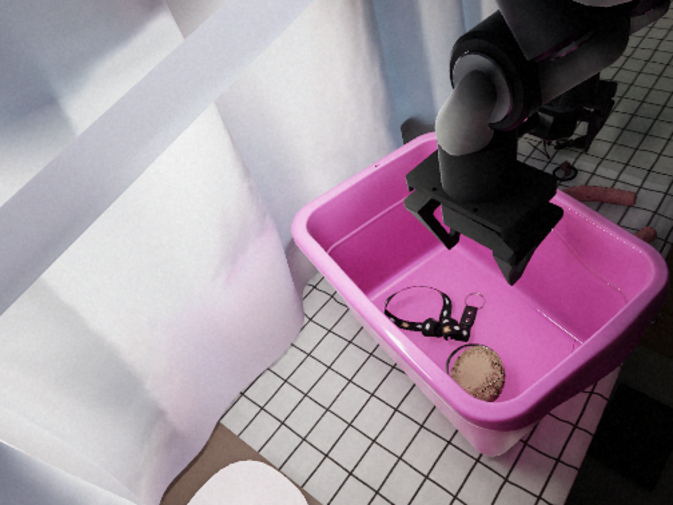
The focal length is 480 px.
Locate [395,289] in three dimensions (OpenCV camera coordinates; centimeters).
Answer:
(9.2, 5.5, 71.4)

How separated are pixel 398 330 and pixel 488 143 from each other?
0.657 ft

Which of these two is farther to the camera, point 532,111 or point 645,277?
point 645,277

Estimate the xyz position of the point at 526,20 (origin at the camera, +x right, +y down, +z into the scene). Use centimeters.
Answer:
(8.6, -10.4, 21.5)

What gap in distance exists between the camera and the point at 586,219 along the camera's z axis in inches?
18.71

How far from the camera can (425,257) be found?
0.736 metres

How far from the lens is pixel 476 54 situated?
10.00 inches

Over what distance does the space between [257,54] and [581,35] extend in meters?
0.209

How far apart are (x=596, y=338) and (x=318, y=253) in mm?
297

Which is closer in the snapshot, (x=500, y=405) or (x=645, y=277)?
(x=500, y=405)

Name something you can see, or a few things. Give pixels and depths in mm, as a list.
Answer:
- pink headband (602, 191): 706 mm
- black printed lanyard (435, 326): 647 mm

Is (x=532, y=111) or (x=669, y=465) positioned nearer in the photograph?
(x=532, y=111)

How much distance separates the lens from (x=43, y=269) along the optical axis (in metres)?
0.277

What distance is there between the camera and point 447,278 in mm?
701

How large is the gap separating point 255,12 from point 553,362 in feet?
1.624

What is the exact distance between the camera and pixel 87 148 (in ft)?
1.020

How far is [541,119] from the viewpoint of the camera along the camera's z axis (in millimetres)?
369

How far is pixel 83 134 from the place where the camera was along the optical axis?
323mm
